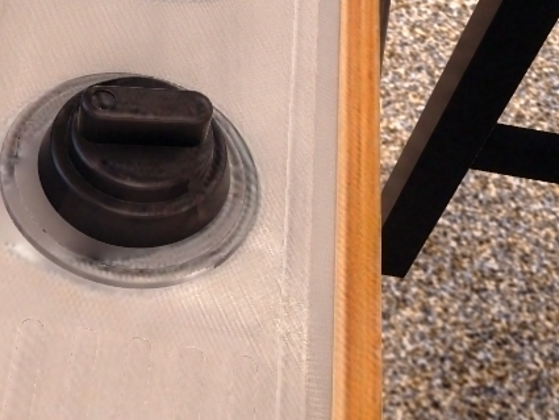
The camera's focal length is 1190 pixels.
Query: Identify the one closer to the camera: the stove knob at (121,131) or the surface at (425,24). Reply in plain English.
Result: Of the stove knob at (121,131) and the surface at (425,24), the shallower in depth is the stove knob at (121,131).
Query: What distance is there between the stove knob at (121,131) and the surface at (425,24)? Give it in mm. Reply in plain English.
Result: The segment joining the stove knob at (121,131) and the surface at (425,24) has a length of 883mm.
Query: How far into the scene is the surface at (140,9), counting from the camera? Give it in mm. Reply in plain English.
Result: From where the picture was taken, the surface at (140,9) is about 251mm away.
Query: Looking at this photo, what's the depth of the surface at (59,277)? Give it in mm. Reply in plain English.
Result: The camera is separated from the surface at (59,277) by 209mm.
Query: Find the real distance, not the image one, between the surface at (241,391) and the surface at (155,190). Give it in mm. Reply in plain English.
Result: A string stretched from the surface at (241,391) to the surface at (155,190) would measure 38mm.
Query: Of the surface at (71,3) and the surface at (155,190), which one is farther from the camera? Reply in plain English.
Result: Of the pair the surface at (155,190) and the surface at (71,3), the one farther out is the surface at (71,3).
